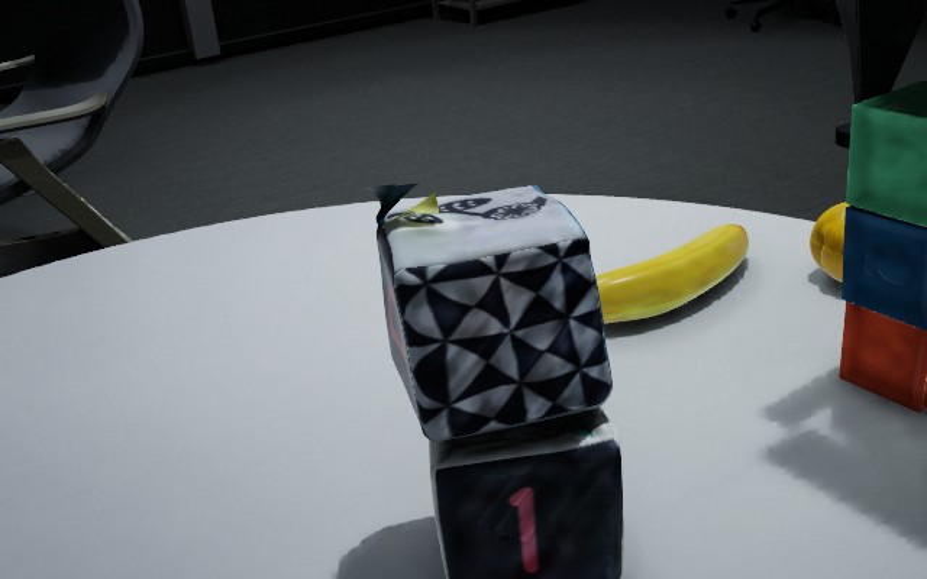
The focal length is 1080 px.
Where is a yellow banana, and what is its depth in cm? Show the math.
Location: (685, 274)
Opposite edges: (665, 253), (685, 302)
Size in pixels = √((685 − 665)² + (302 − 253)²) = 53 px
Real size ≈ 3.4 cm
Depth = focal length × real size ÷ size in pixels = 1080 × 3.4 ÷ 53 = 69.3 cm
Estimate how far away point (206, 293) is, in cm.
81.3
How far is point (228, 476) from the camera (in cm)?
58.0
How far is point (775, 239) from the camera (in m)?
0.801
